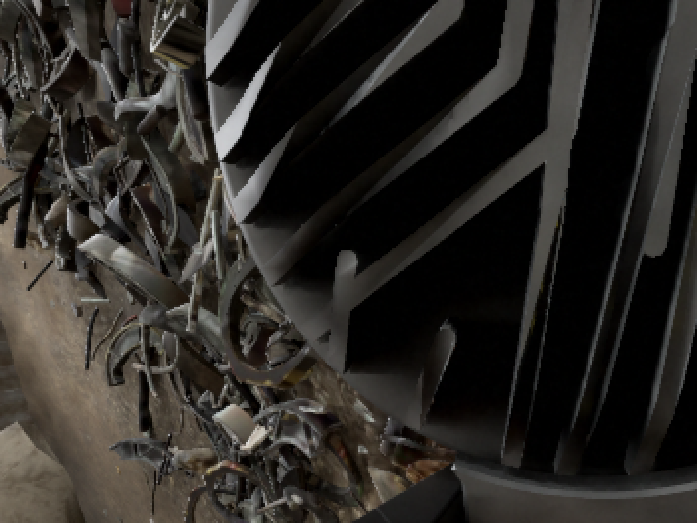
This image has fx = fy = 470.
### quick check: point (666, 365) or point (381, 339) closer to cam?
point (666, 365)

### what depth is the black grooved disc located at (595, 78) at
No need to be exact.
0.07 m

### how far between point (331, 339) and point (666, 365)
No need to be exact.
0.05 m

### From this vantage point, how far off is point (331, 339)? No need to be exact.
0.08 m

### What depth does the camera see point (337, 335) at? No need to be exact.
0.08 m

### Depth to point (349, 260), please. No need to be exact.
0.07 m

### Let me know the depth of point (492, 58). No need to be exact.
0.07 m

